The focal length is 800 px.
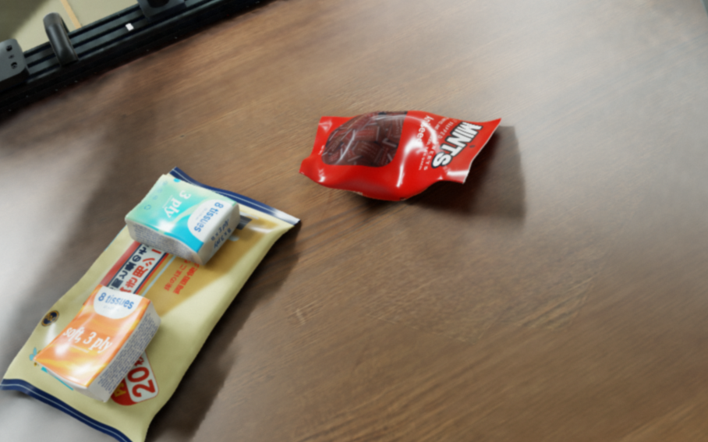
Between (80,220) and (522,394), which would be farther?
(80,220)

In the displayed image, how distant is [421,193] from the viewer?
0.646m

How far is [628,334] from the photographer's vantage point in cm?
53.4

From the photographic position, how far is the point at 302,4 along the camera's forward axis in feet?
2.780

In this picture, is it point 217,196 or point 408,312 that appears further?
point 217,196

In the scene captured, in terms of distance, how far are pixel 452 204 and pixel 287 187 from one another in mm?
143

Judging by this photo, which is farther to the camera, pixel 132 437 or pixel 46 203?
pixel 46 203

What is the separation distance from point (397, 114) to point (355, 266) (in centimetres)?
13.3

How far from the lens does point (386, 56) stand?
0.766 metres

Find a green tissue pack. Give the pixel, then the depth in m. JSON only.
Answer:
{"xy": [203, 227], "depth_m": 0.595}

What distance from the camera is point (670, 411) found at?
49.5 centimetres

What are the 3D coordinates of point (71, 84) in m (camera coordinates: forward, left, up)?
(0.832, 0.295, 0.142)

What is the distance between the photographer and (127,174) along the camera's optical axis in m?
0.726

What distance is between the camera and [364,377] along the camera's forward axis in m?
0.549

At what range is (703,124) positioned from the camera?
25.13 inches

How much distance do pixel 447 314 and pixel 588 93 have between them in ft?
0.812

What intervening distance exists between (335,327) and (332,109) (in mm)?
234

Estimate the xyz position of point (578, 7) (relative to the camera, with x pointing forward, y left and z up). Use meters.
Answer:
(0.760, -0.212, 0.202)
